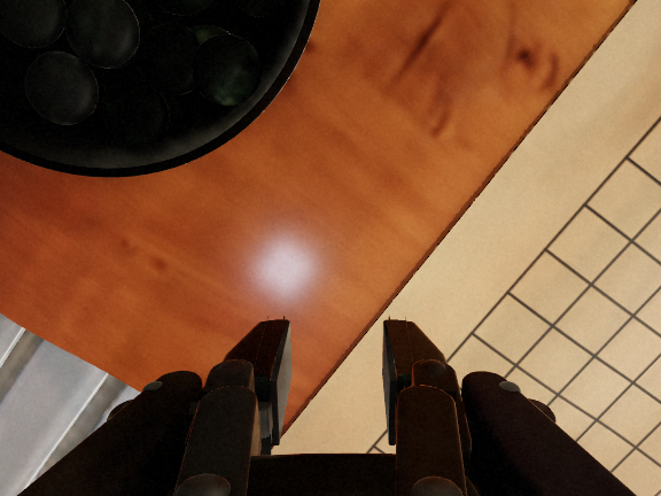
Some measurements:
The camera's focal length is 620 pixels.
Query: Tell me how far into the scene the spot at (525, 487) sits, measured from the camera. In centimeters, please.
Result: 10.8
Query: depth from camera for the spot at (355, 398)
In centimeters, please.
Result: 27.0
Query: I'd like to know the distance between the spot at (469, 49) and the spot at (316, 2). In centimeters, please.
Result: 8.2
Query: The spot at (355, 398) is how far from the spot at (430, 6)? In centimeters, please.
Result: 16.2
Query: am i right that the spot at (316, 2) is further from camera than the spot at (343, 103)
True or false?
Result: false
